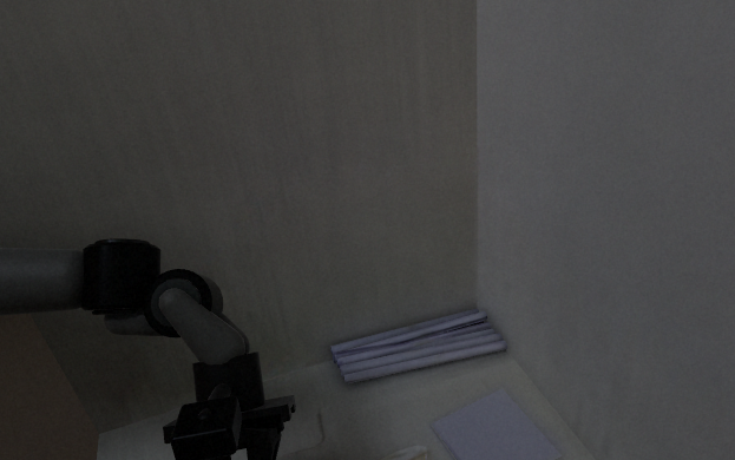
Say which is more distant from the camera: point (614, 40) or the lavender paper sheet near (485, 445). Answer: the lavender paper sheet near (485, 445)
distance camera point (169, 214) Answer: 56.4 centimeters
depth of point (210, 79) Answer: 51.3 centimeters
